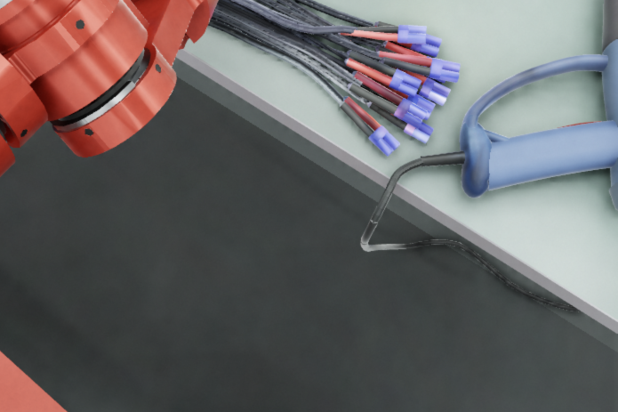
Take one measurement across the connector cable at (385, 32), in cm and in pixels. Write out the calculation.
True size ≈ 6.3 cm
Edges: (354, 31), (425, 35)
Apparent size = sqrt((425 - 354)^2 + (35 - 31)^2) = 71 px
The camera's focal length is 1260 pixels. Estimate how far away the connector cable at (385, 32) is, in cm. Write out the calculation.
Distance = focal length * true size / apparent size = 1260 * 6.3 / 71 = 111.8 cm
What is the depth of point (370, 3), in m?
1.13
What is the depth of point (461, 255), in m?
1.86
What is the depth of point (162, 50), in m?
0.73
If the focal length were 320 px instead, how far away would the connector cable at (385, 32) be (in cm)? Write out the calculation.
Distance = focal length * true size / apparent size = 320 * 6.3 / 71 = 28.4 cm
